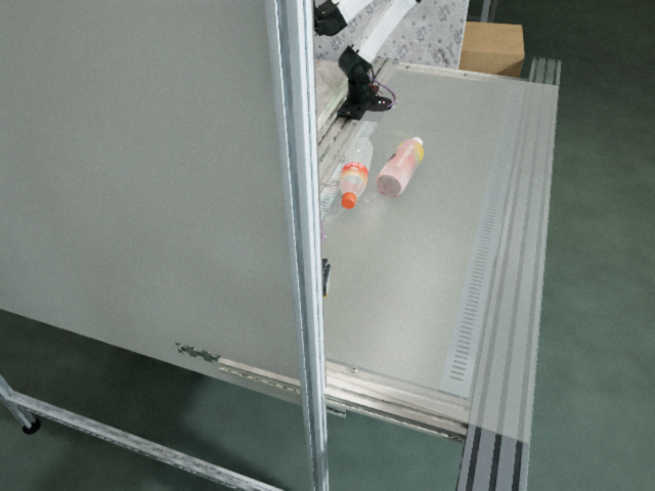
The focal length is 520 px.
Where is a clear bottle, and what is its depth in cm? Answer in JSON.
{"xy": [356, 181], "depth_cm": 116.0}
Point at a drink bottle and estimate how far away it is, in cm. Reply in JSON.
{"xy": [392, 175], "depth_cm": 115.8}
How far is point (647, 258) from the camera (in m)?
2.150
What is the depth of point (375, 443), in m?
1.588
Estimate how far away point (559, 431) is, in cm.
160.7
